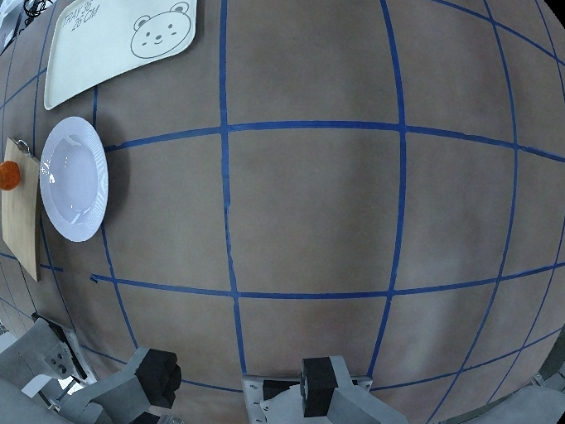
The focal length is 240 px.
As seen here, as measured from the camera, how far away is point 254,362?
1.235 ft

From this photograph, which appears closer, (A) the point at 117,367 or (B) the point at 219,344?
(B) the point at 219,344

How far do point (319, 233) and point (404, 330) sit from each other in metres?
0.237

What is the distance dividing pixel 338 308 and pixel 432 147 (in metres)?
0.272

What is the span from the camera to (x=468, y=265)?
314mm

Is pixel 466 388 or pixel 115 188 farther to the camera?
pixel 466 388

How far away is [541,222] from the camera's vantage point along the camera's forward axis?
284 millimetres

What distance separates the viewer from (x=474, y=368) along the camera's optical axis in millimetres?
358

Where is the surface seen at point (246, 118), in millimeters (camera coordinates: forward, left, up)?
(298, 46, 123)

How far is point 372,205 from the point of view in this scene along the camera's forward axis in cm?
30.9

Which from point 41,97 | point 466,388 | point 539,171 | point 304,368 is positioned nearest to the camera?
point 304,368

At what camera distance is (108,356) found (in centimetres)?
42.4

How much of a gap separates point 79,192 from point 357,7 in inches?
21.73

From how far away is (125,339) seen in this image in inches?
15.73

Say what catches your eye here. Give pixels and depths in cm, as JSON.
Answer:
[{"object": "orange", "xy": [5, 182], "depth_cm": 27.6}, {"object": "white round plate", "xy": [73, 149], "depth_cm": 31.5}, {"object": "wooden cutting board", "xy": [20, 203], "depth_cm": 34.2}, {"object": "white tray", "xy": [103, 51], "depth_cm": 28.0}]

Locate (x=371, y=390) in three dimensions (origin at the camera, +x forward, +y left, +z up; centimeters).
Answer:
(37.7, -18.8, -36.1)

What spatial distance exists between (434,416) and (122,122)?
0.973 meters

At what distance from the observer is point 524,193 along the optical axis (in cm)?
28.0
